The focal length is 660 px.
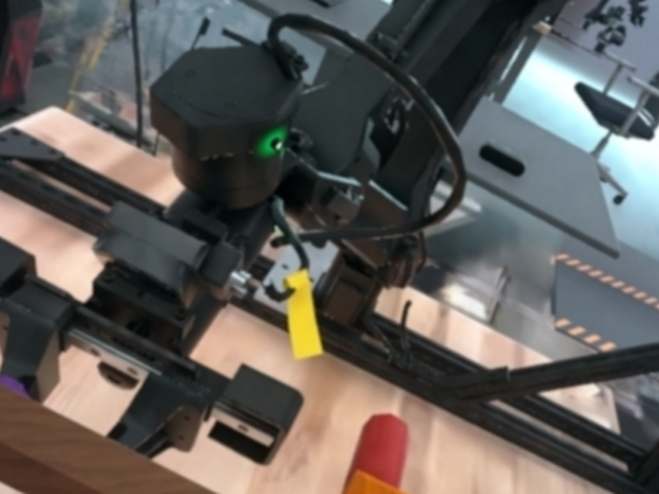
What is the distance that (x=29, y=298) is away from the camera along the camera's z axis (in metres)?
0.314

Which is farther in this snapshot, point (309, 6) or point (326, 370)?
point (309, 6)

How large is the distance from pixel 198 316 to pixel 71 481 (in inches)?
7.08

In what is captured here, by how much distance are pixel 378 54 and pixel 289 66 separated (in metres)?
0.081

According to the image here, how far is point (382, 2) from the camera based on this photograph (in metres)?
1.640

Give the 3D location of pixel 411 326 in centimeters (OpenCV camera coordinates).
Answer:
(9.4, 9.0, 74.2)

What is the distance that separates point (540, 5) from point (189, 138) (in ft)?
0.978

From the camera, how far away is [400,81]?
0.252 meters

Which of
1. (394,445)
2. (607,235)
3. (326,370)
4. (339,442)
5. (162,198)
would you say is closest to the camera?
(394,445)

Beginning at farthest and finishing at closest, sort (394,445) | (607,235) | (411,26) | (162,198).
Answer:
(607,235) → (162,198) → (411,26) → (394,445)

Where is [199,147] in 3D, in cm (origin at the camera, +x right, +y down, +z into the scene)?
(-5.8, -4.5, 30.5)

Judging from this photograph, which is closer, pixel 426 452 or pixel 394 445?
pixel 394 445

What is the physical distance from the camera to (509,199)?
47.06 inches

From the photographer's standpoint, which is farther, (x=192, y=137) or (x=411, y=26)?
(x=411, y=26)

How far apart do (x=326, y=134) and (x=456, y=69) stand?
0.160 meters

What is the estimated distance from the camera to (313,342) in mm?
284

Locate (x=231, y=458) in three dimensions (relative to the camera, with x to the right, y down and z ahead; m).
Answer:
(-0.073, 0.161, 0.509)

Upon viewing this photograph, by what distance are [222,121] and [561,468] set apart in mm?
526

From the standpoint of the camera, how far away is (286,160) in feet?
1.217

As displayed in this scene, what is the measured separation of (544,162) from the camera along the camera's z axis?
1.445 m

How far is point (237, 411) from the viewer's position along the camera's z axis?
0.324 metres

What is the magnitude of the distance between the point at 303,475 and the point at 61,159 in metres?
0.413

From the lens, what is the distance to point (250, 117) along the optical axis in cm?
30.4
